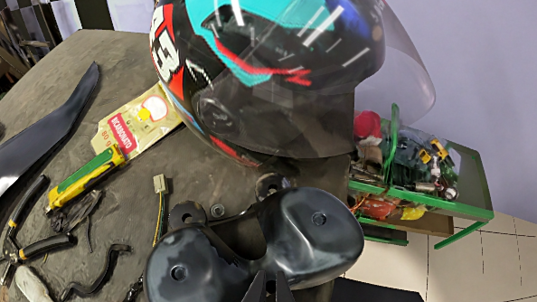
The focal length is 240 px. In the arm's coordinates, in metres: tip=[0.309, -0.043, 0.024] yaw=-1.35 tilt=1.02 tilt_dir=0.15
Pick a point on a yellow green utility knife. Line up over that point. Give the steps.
Yellow green utility knife: at (80, 185)
Going straight down, the gripper lands at: (265, 284)
Offset right in the image ≈ -0.234 m
Offset up in the image ≈ 0.080 m
Image right, in the arm's axes = (cos(yaw), sin(yaw)) = (cos(-1.35), sin(-1.35)) = (0.219, -0.976)
Image up, in the arm's axes = (-sin(yaw), cos(yaw)) = (0.976, 0.219)
Move = offset right × image right + offset up × image up = -0.234 × (0.219, -0.976) + 0.080 × (0.976, 0.219) = (0.027, 0.246) m
Target = tip + move = (0.309, -0.043) + (0.027, 0.246) = (0.336, 0.203) m
Distance to move = √(0.027² + 0.246²) = 0.247 m
Lined up already (within 0.02 m)? 0.247 ≥ 0.02, so no
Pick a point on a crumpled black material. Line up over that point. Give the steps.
Crumpled black material: at (71, 222)
Going straight down, the gripper lands at: (265, 284)
Offset right in the image ≈ -0.233 m
Offset up in the image ≈ 0.033 m
Image right, in the arm's axes = (cos(yaw), sin(yaw)) = (cos(-1.35), sin(-1.35)) = (0.219, -0.976)
Image up, in the arm's axes = (-sin(yaw), cos(yaw)) = (0.976, 0.219)
Move = offset right × image right + offset up × image up = -0.233 × (0.219, -0.976) + 0.033 × (0.976, 0.219) = (-0.019, 0.235) m
Target = tip + move = (0.309, -0.043) + (-0.019, 0.235) = (0.290, 0.192) m
Distance to move = √((-0.019)² + 0.235²) = 0.236 m
Lined up already (within 0.02 m)? 0.236 ≥ 0.02, so no
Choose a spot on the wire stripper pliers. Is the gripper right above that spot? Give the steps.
Wire stripper pliers: at (51, 240)
Going straight down, the gripper lands at: (265, 284)
Offset right in the image ≈ -0.256 m
Offset up in the image ≈ 0.001 m
Image right, in the arm's axes = (cos(yaw), sin(yaw)) = (cos(-1.35), sin(-1.35)) = (0.219, -0.976)
Image up, in the arm's axes = (-sin(yaw), cos(yaw)) = (0.976, 0.219)
Move = offset right × image right + offset up × image up = -0.256 × (0.219, -0.976) + 0.001 × (0.976, 0.219) = (-0.055, 0.250) m
Target = tip + move = (0.309, -0.043) + (-0.055, 0.250) = (0.254, 0.207) m
Distance to move = √((-0.055)² + 0.250²) = 0.256 m
Lined up (within 0.02 m)? 0.256 ≥ 0.02, so no
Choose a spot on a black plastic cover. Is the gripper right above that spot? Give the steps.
Black plastic cover: at (306, 254)
Going straight down, the gripper lands at: (265, 284)
Offset right in the image ≈ 0.029 m
Offset up in the image ≈ 0.022 m
Image right, in the arm's axes = (cos(yaw), sin(yaw)) = (cos(-1.35), sin(-1.35)) = (0.219, -0.976)
Image up, in the arm's axes = (-sin(yaw), cos(yaw)) = (0.976, 0.219)
Move = offset right × image right + offset up × image up = 0.029 × (0.219, -0.976) + 0.022 × (0.976, 0.219) = (0.028, -0.023) m
Target = tip + move = (0.309, -0.043) + (0.028, -0.023) = (0.337, -0.066) m
Distance to move = √(0.028² + (-0.023)²) = 0.036 m
Lined up (within 0.02 m)? 0.036 ≥ 0.02, so no
